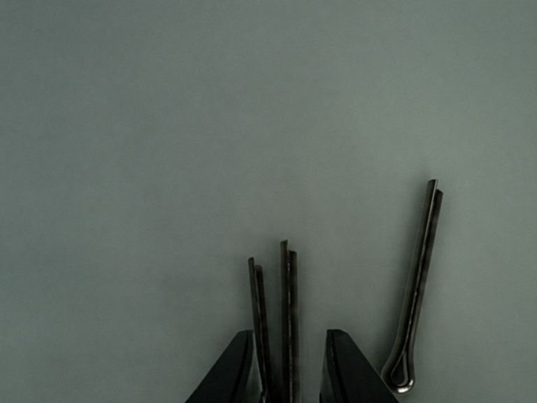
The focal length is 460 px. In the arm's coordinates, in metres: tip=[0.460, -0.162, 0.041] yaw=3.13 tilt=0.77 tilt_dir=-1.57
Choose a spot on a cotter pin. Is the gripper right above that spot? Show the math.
Cotter pin: at (294, 362)
Spot straight below the gripper: (290, 356)
Error right in the picture: about 0.001 m
Error up in the picture: about -0.002 m
Picture right, in the arm's axes = (cos(yaw), sin(yaw)) = (cos(3.13), sin(3.13)) = (-1.000, 0.012)
Picture up, in the arm's axes = (-sin(yaw), cos(yaw)) = (-0.012, -1.000)
Move = error right * picture right + error up * picture up = 0.001 * (-1.000, 0.012) + (-0.002) * (-0.012, -1.000) = (-0.001, 0.002) m
Target = tip + move = (0.460, -0.162) + (-0.001, 0.002) = (0.459, -0.160) m
Distance to move = sqrt((-0.001)^2 + 0.002^2) = 0.002 m
Lined up (within 0.02 m)? 0.002 < 0.02, so yes
